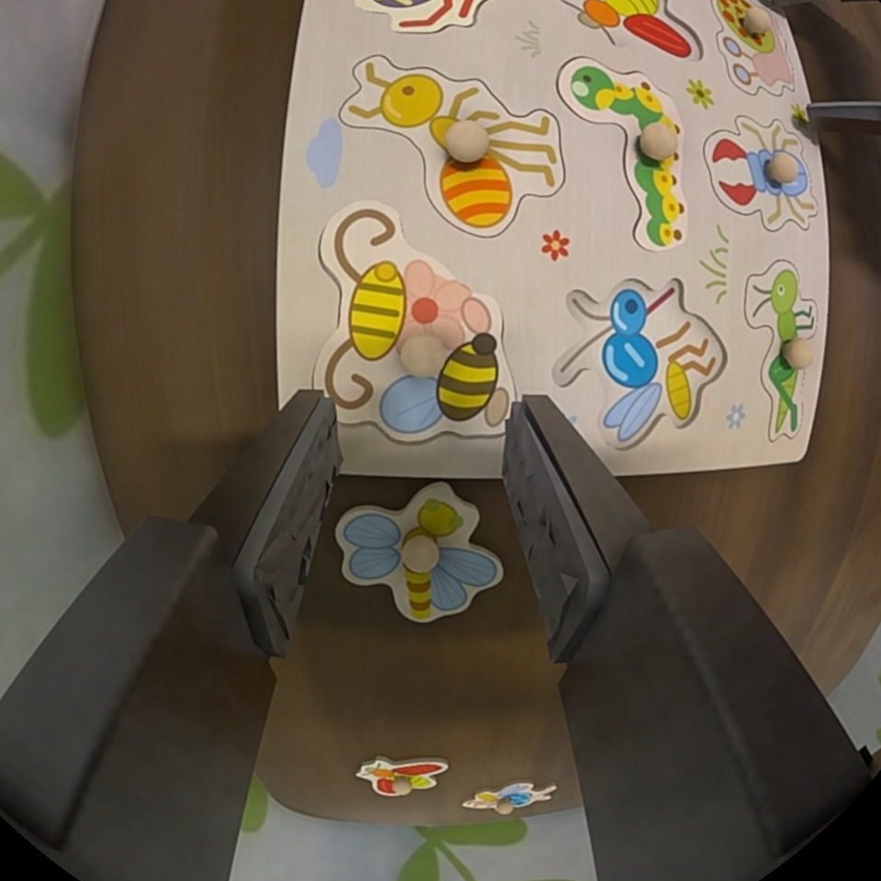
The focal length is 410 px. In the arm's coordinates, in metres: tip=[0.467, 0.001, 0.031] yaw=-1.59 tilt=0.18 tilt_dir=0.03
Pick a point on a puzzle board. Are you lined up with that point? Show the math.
Puzzle board: pixel (618, 3)
Going straight down, the gripper lands at: (423, 376)
Gap right in the image ≈ 0.072 m
Gap up in the image ≈ 0.149 m
Image right, in the arm's axes = (cos(yaw), sin(yaw)) = (cos(-1.59), sin(-1.59)) = (-0.019, -1.000)
Image up, in the arm's axes = (-sin(yaw), cos(yaw)) = (1.000, -0.019)
Move = gap right × image right + gap up × image up = 0.072 × (-0.019, -1.000) + 0.149 × (1.000, -0.019) = (0.148, -0.075) m
New position = tip + move = (0.467, 0.001) + (0.148, -0.075) = (0.615, -0.074) m
Distance to move = √(0.148² + (-0.075)²) = 0.166 m
Lined up (within 0.02 m)? 0.166 ≥ 0.02, so no
